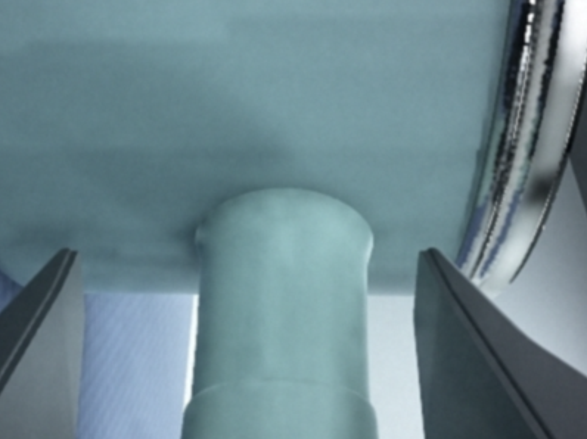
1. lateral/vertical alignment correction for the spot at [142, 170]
left by 0.6 inches and up by 0.6 inches
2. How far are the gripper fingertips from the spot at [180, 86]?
1.2 inches
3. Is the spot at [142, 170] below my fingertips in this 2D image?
no
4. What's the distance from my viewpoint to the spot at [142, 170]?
5.2 inches
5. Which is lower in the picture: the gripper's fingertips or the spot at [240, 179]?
the gripper's fingertips
